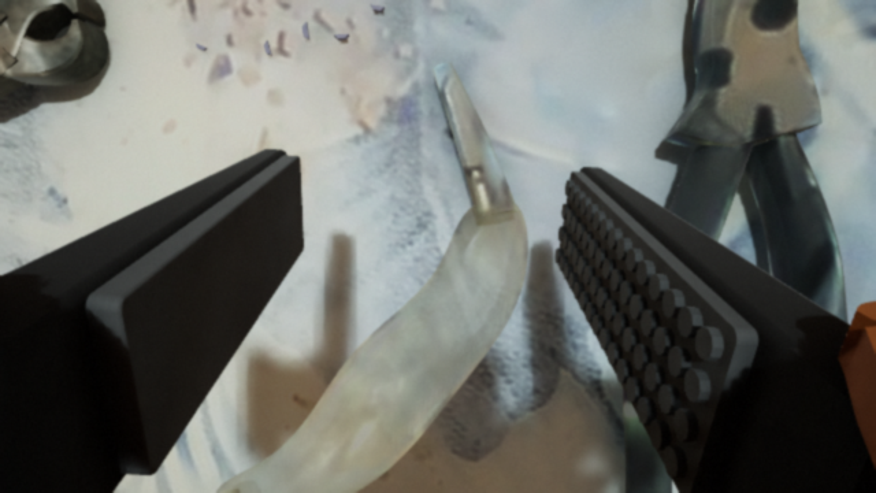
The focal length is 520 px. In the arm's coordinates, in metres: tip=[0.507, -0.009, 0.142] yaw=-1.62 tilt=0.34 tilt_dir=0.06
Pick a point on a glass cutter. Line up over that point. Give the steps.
Glass cutter: pixel (392, 419)
Going straight down, the gripper lands at: (438, 213)
Error right in the picture ≈ -0.010 m
Error up in the picture ≈ -0.063 m
Picture right, in the arm's axes = (cos(yaw), sin(yaw)) = (cos(-1.62), sin(-1.62)) = (-0.049, -0.999)
Picture up, in the arm's axes = (-sin(yaw), cos(yaw)) = (0.999, -0.049)
Move = error right × picture right + error up × picture up = -0.010 × (-0.049, -0.999) + (-0.063) × (0.999, -0.049) = (-0.062, 0.013) m
Target = tip + move = (0.507, -0.009) + (-0.062, 0.013) = (0.445, 0.004) m
Distance to move = √((-0.062)² + 0.013²) = 0.063 m
Lined up before the move (within 0.02 m)? 0.063 ≥ 0.02, so no
